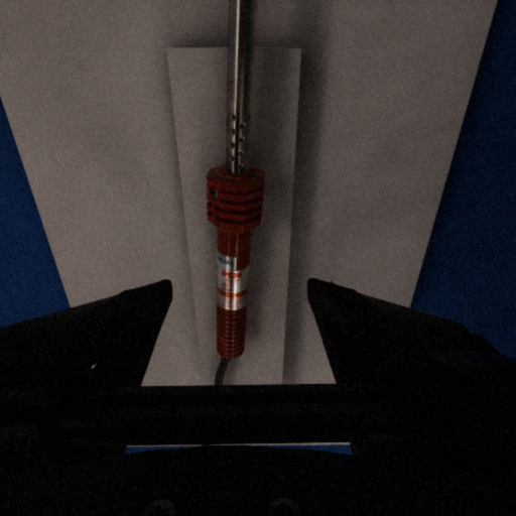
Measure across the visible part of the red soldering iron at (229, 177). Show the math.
Real size ≈ 2.5 cm
Opposite edges: (206, 175), (264, 181)
Apparent size = √((264 - 206)² + (181 - 175)²) = 58 px
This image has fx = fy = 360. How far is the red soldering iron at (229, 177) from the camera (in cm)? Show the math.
Distance from the camera = focal length × real size / apparent size = 360 × 2.5 / 58 = 15.5 cm
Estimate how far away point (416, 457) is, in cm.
7.6
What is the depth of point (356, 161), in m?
0.184
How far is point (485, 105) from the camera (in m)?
0.187
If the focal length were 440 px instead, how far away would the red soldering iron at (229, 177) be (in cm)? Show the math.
Distance from the camera = focal length × real size / apparent size = 440 × 2.5 / 58 = 19.0 cm
